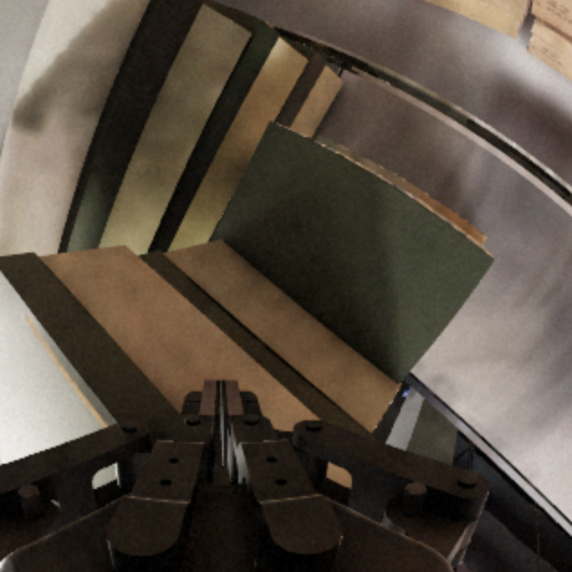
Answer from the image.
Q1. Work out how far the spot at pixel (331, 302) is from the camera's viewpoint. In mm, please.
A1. About 335 mm

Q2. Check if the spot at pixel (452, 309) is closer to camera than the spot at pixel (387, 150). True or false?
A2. True

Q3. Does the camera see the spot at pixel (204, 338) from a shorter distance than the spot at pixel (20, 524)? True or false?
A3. False

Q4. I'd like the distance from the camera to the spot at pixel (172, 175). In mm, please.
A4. About 375 mm

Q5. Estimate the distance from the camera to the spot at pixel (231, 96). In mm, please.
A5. About 362 mm

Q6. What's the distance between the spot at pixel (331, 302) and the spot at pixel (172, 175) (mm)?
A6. About 209 mm

